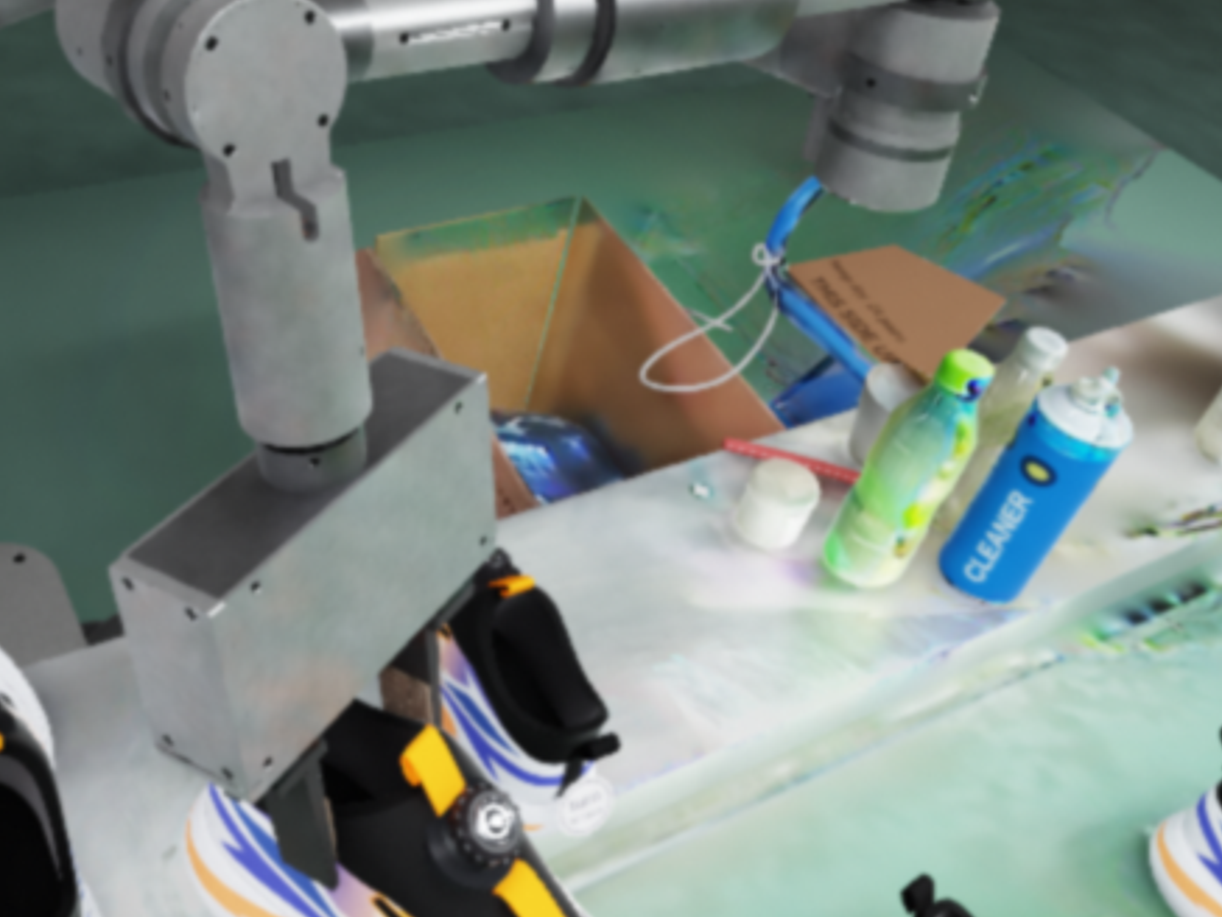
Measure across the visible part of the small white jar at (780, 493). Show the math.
Actual span ≈ 6.6 cm
Opposite edges: (756, 541), (795, 464)
Apparent span = √((795 - 756)² + (541 - 464)²) = 86 px
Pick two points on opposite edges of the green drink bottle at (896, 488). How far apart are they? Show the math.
Actual span ≈ 5.5 cm
Opposite edges: (862, 469), (933, 510)
Apparent span = √((933 - 862)² + (510 - 469)²) = 82 px
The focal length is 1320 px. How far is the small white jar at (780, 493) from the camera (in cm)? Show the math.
Depth = focal length × actual span / apparent span = 1320 × 6.6 / 86 = 101.3 cm
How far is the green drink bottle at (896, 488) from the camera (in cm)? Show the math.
Depth = focal length × actual span / apparent span = 1320 × 5.5 / 82 = 88.5 cm
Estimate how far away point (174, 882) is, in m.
0.747
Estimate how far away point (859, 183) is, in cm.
61.9
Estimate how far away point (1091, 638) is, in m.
1.050
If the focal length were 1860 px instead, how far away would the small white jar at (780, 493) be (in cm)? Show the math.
Depth = focal length × actual span / apparent span = 1860 × 6.6 / 86 = 142.7 cm
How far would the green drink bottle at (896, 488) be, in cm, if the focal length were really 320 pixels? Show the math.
Depth = focal length × actual span / apparent span = 320 × 5.5 / 82 = 21.5 cm
